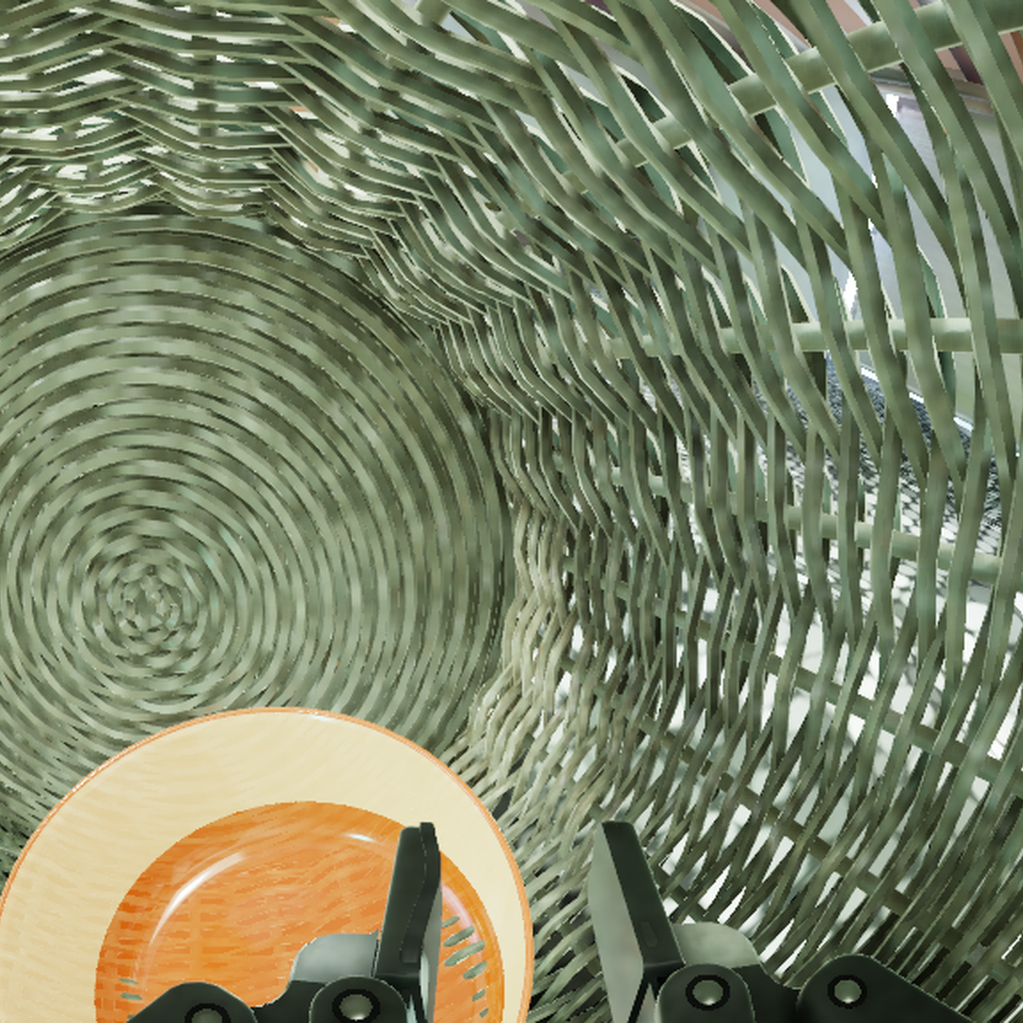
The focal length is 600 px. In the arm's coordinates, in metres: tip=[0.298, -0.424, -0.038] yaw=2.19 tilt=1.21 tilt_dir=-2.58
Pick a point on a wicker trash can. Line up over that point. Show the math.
Wicker trash can: at (107, 546)
Spot straight below the gripper: (485, 921)
Offset right in the image ≈ -0.097 m
Offset up in the image ≈ 0.045 m
Image right, in the arm's axes = (cos(yaw), sin(yaw)) = (cos(2.19), sin(2.19)) = (-0.580, 0.814)
Image up, in the arm's axes = (-sin(yaw), cos(yaw)) = (-0.814, -0.580)
Move = offset right * image right + offset up * image up = -0.097 * (-0.580, 0.814) + 0.045 * (-0.814, -0.580) = (0.020, -0.105) m
New position = tip + move = (0.298, -0.424) + (0.020, -0.105) = (0.318, -0.529) m
Distance to move = sqrt(0.020^2 + (-0.105)^2) = 0.107 m
Lined up before the move (within 0.02 m)? 0.107 >= 0.02, so no
